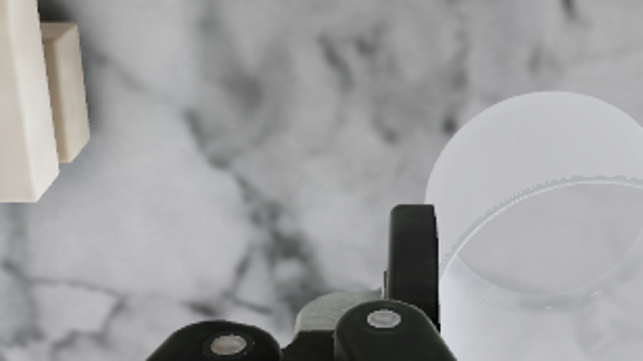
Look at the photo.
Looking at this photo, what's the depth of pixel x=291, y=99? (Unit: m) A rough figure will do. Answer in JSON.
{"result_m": 0.22}
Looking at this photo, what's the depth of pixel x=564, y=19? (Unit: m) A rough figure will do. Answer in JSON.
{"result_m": 0.21}
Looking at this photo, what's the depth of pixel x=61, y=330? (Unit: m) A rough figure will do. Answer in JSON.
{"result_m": 0.24}
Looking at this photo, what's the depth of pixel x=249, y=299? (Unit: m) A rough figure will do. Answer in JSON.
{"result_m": 0.24}
